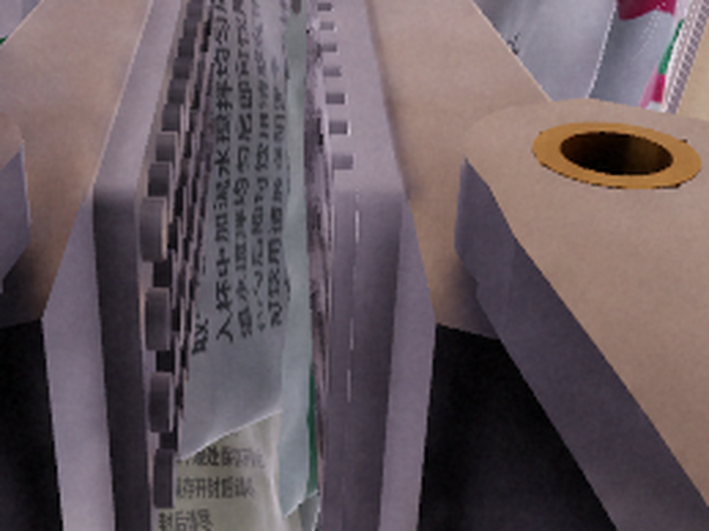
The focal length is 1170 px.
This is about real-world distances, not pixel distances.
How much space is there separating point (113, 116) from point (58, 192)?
10 millimetres

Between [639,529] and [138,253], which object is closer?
[639,529]

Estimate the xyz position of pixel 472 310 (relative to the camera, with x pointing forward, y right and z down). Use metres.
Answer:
(0.043, 0.004, 0.002)

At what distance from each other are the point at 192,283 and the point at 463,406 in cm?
4.0

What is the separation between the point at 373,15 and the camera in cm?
7.4

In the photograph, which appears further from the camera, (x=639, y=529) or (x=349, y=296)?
(x=349, y=296)

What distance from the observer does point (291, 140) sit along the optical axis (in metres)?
0.114

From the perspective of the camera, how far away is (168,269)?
0.060 meters

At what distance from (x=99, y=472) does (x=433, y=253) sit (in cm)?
2.1

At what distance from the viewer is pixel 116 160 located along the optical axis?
0.055 m

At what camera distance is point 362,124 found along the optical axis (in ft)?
0.198

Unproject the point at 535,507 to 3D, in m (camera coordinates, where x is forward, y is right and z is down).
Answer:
(0.045, 0.007, 0.009)

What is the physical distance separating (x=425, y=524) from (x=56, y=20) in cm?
4.1

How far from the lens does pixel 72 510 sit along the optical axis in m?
0.048

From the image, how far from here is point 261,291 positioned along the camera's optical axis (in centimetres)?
13.7

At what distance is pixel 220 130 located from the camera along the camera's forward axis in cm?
12.9
